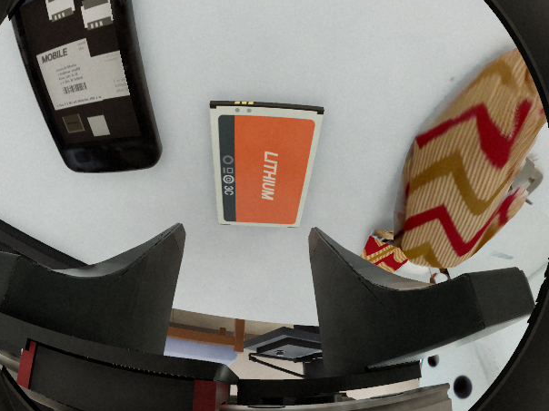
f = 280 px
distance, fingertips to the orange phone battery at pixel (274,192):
1 inch
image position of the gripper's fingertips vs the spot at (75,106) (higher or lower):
lower
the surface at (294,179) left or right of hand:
right
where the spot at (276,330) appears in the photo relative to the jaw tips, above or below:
below
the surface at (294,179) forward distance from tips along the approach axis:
1 inch
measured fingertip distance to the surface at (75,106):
4 inches
